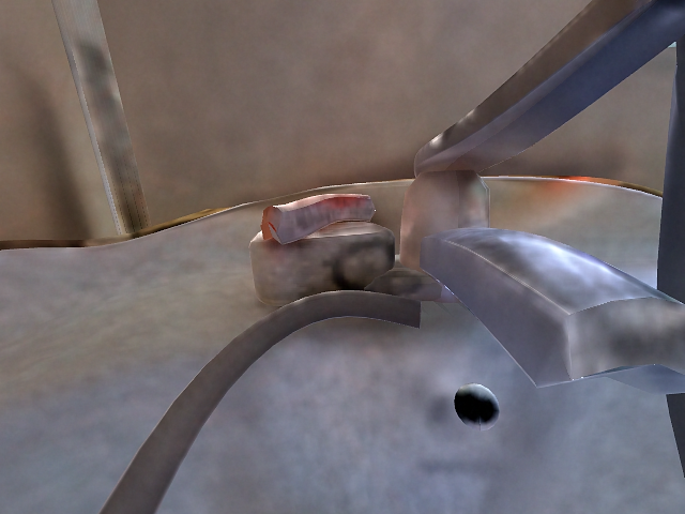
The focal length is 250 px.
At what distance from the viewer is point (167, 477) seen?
0.227 feet

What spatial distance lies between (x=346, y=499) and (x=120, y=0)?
33.1cm

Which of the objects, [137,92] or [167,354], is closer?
[167,354]

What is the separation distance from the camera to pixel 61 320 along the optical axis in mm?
132

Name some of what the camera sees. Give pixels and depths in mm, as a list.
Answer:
- metallic tap (636, 337): 42 mm
- tap lever (606, 27): 39 mm

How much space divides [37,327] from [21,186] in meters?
0.092

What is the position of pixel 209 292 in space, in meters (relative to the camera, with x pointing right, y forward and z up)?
(-0.083, 0.159, -0.022)

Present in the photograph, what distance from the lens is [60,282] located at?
5.62 inches

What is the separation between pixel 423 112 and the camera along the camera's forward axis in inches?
7.20

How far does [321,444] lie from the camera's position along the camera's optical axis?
0.118m

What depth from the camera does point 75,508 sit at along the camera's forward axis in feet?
0.295

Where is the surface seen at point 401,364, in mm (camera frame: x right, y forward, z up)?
(27, 117, -50)

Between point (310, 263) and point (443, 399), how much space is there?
0.294ft

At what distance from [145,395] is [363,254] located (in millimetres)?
109

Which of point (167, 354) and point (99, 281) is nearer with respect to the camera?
point (167, 354)

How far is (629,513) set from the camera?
11.2 centimetres

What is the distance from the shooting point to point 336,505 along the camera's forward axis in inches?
4.70

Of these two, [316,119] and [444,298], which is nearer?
[444,298]
